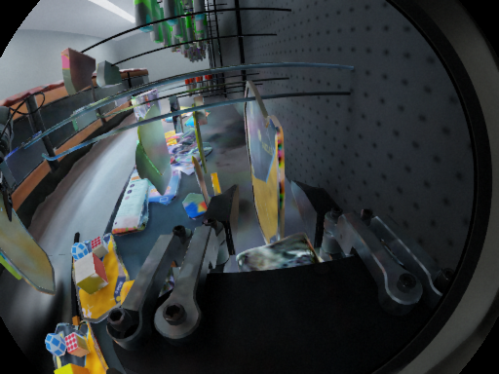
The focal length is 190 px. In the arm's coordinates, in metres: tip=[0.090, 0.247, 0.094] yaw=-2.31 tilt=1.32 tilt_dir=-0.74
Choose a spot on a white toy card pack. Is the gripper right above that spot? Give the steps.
White toy card pack: pixel (129, 223)
Spot straight below the gripper: (268, 274)
Offset right in the image ≈ -0.297 m
Offset up in the image ≈ 0.145 m
Image right, in the arm's axes = (cos(yaw), sin(yaw)) = (cos(-2.31), sin(-2.31)) = (-0.674, -0.739)
Image up, in the arm's axes = (-sin(yaw), cos(yaw)) = (0.739, -0.674)
Move = offset right * image right + offset up * image up = -0.297 * (-0.674, -0.739) + 0.145 * (0.739, -0.674) = (0.307, 0.122) m
Goal = tip + move = (0.090, 0.247) + (0.307, 0.122) = (0.397, 0.369) m
Length of the move = sqrt(0.307^2 + 0.122^2) = 0.330 m
Lined up (within 0.02 m)? 0.330 >= 0.02, so no
